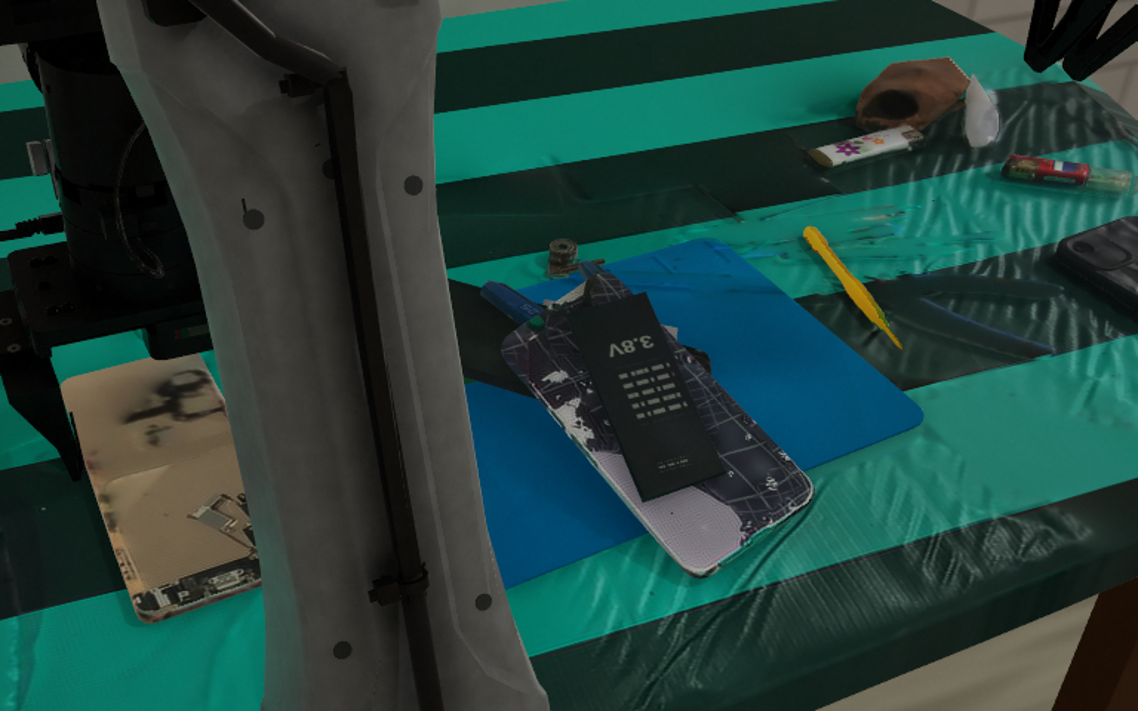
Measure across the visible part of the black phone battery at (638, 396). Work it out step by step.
True size ~ 4.2 cm
Edge pixels: (604, 411), (683, 378)
Size in pixels = sqrt((683 - 604)**2 + (411 - 378)**2) = 86 px
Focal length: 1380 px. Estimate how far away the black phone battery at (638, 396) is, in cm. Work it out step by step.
Depth = focal length * true size / size in pixels = 1380 * 4.2 / 86 = 67.4 cm
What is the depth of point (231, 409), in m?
0.313
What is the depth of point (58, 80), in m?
0.515
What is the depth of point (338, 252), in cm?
28.0
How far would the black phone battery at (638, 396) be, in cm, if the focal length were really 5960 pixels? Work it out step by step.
Depth = focal length * true size / size in pixels = 5960 * 4.2 / 86 = 291.1 cm
